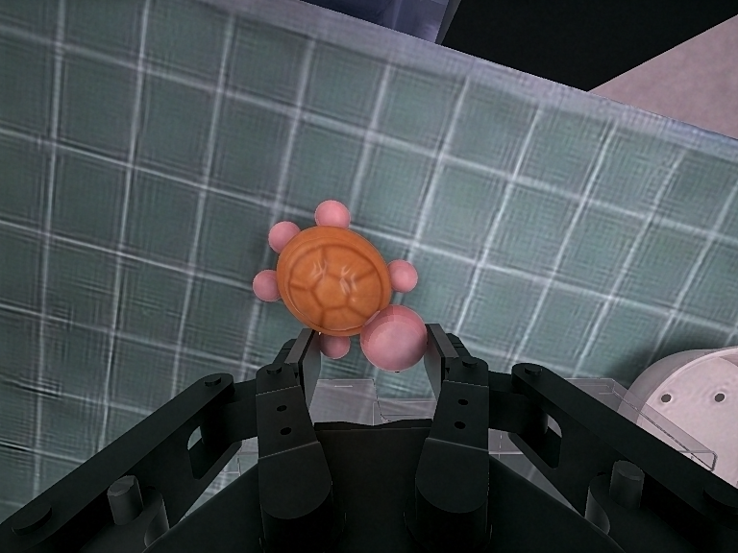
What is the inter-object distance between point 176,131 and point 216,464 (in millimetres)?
156

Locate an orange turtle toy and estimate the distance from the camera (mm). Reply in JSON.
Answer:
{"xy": [326, 291], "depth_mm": 127}

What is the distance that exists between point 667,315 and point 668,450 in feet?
0.523

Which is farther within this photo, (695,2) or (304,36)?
(695,2)

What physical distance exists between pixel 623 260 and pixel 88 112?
0.291 m

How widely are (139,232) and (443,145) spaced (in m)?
0.169

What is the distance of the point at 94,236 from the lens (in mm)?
177

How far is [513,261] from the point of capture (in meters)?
0.180

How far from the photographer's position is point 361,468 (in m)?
0.069

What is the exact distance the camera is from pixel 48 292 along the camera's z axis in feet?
0.602

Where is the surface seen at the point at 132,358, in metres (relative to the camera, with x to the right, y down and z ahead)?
(-0.140, 0.049, 0.192)

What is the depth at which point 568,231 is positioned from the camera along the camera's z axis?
0.577 ft

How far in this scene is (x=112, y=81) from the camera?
6.30 inches

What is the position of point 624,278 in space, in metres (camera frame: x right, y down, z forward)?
(0.143, 0.001, 0.182)

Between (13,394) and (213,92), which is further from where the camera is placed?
(13,394)

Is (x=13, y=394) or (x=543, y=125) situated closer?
(x=543, y=125)

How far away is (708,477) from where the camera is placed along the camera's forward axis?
2.46 inches

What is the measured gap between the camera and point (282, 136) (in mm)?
166
